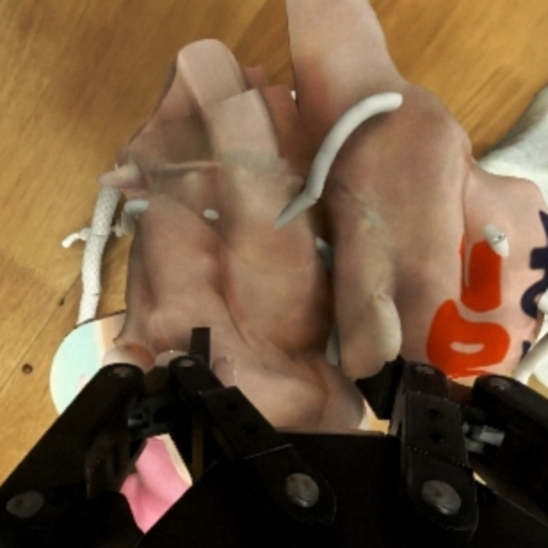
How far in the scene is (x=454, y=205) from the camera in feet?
0.45

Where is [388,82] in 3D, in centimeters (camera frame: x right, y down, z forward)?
(3.5, -6.0, 14.3)

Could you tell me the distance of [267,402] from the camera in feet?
0.47

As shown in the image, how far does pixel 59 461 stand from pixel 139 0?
301 millimetres

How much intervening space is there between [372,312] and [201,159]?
0.08 m

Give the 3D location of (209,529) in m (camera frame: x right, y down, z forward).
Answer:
(-0.012, 0.046, 0.066)

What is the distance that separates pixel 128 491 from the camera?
0.36 meters

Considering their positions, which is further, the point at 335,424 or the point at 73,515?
the point at 335,424

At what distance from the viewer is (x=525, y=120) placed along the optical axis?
13.00 inches

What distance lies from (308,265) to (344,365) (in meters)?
0.04

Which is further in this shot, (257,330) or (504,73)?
(504,73)

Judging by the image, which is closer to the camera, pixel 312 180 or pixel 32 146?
pixel 312 180

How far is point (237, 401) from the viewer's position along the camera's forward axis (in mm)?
94

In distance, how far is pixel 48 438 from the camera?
0.08 meters

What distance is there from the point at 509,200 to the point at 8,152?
0.31m

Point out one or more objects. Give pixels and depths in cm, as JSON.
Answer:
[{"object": "thick white rope", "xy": [91, 251], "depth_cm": 28.0}]

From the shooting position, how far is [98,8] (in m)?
0.27

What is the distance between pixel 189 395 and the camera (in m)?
0.10
